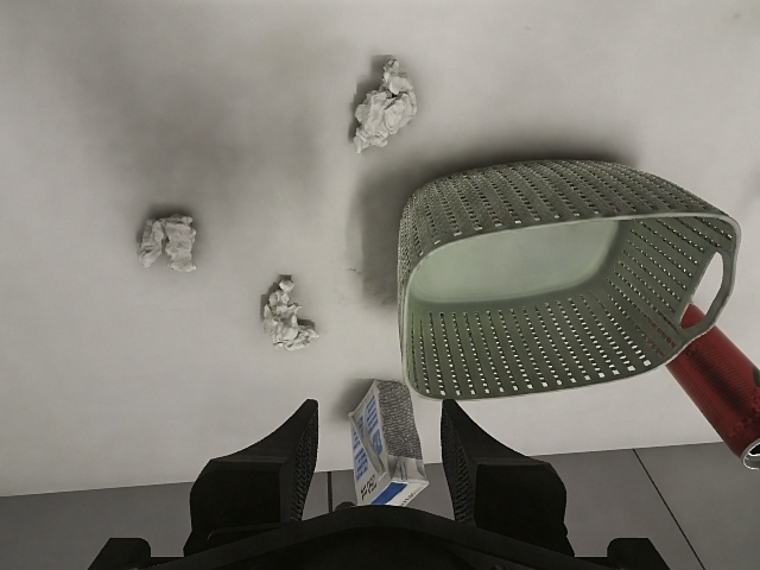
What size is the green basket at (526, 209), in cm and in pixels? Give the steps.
Real size ≈ 21.7 cm
Edges: (397, 290), (737, 259)
Apparent size = √((737 − 397)² + (290 − 259)²) = 341 px
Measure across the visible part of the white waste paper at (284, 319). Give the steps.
Real size ≈ 5.1 cm
Edges: (271, 293), (299, 348)
Apparent size = √((299 − 271)² + (348 − 293)²) = 62 px
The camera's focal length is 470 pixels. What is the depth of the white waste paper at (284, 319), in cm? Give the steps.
Distance = focal length × real size / apparent size = 470 × 5.1 / 62 = 38.7 cm
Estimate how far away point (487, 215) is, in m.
0.266
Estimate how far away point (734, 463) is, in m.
0.622
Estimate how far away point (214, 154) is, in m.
0.306
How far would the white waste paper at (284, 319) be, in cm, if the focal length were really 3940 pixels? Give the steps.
Distance = focal length × real size / apparent size = 3940 × 5.1 / 62 = 324.1 cm
